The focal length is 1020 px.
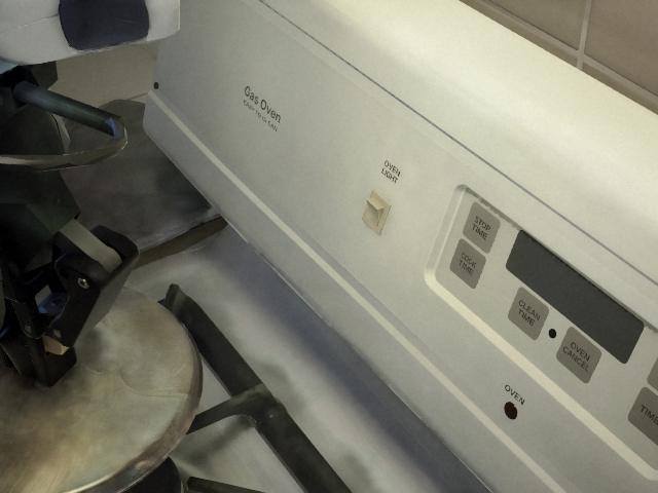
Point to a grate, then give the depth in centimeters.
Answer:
[254,401], 62.7 centimeters

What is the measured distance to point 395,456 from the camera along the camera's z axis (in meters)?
0.622

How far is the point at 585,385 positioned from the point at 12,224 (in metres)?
0.242

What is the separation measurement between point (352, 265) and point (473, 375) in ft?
0.310

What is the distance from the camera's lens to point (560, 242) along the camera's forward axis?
41.3 cm

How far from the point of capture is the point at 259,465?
2.100 ft

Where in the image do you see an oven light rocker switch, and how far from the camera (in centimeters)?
(377, 207), 49.3 centimeters

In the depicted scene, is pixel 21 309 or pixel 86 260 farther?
pixel 21 309

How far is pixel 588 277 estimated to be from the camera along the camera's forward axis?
1.326 ft

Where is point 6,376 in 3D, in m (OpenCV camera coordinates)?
(-0.156, 0.063, 0.493)

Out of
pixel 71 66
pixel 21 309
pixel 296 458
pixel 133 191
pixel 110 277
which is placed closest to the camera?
pixel 110 277

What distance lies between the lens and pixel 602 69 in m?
0.502

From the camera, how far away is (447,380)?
47.3 cm

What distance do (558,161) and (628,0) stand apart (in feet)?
0.362

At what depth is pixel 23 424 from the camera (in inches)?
18.61

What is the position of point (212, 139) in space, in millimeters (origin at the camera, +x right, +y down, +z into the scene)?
(-70, -65, 614)

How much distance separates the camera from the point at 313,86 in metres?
0.531

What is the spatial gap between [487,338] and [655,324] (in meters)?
0.088

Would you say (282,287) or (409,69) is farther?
(282,287)
